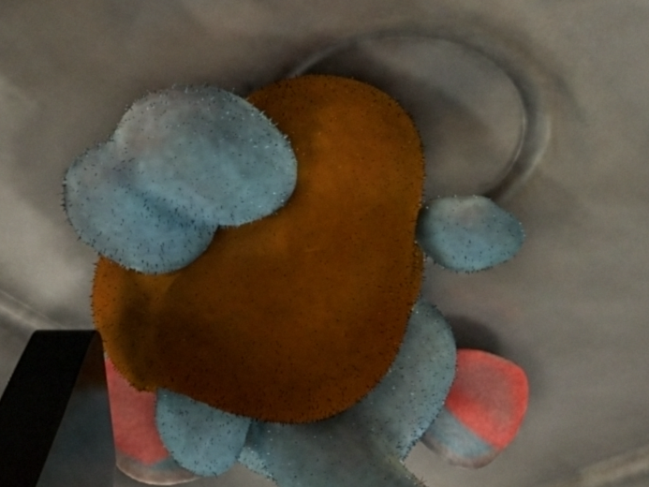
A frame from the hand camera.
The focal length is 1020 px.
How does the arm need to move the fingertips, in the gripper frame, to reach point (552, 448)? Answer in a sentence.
The displacement from the fingertips to point (552, 448) in the end-effector frame is 33 millimeters right, 65 millimeters down and 57 millimeters forward.

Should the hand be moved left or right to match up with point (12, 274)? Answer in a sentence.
Aligning the TCP with point (12, 274) requires a shift to the left.

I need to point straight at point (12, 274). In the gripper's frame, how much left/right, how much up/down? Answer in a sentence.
To center point (12, 274) on the tool axis, the gripper moves 61 millimeters left and 10 millimeters down.

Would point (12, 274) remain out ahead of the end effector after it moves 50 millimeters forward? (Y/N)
N

